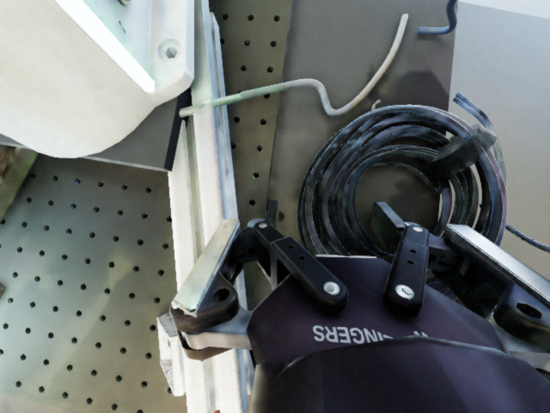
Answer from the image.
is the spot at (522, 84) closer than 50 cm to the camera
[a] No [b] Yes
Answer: [a] No
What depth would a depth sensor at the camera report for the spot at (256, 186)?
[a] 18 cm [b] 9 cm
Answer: [a] 18 cm
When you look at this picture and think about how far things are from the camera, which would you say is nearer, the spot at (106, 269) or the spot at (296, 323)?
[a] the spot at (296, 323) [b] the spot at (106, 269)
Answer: [a] the spot at (296, 323)
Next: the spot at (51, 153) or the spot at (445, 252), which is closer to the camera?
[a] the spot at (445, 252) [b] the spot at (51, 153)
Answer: [a] the spot at (445, 252)
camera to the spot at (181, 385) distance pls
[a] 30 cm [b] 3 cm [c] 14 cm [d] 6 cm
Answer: [c] 14 cm
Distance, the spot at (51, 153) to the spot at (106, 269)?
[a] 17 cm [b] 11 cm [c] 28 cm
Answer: [b] 11 cm
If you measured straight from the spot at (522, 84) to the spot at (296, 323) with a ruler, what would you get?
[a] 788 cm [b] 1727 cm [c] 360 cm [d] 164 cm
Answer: [d] 164 cm
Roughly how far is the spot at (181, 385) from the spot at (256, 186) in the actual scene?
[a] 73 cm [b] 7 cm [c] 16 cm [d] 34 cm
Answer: [c] 16 cm
